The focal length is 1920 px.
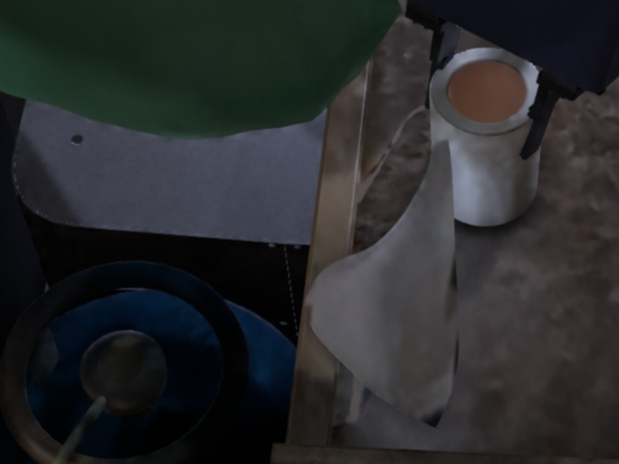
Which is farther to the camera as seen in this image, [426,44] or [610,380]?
[426,44]

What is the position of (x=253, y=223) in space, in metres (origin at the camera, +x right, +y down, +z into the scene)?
(-0.055, -0.008, 1.911)

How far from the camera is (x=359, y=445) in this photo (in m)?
1.169

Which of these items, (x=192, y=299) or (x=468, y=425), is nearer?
(x=468, y=425)

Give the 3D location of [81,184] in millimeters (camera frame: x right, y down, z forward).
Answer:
(-232, -49, 1951)

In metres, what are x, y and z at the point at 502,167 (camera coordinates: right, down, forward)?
(0.120, -0.040, 1.185)

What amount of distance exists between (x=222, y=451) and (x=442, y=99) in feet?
2.046

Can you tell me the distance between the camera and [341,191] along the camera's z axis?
1.247m

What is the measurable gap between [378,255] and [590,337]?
0.143 meters

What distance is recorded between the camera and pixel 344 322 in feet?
3.854

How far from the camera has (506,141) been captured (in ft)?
3.815

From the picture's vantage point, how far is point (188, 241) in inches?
75.47

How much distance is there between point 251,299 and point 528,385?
2.752ft

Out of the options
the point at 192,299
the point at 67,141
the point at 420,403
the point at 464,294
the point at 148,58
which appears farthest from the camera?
the point at 67,141

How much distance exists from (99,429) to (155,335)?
0.110 meters

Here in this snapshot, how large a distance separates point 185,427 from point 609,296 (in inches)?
23.65

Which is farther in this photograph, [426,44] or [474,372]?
[426,44]

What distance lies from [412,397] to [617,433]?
0.129 metres

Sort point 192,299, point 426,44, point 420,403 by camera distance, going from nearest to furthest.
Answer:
point 420,403
point 426,44
point 192,299

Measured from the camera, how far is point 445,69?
3.893ft

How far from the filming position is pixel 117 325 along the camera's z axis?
1.790 metres

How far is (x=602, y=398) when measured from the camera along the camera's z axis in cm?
117.6

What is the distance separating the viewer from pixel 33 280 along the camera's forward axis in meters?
2.203
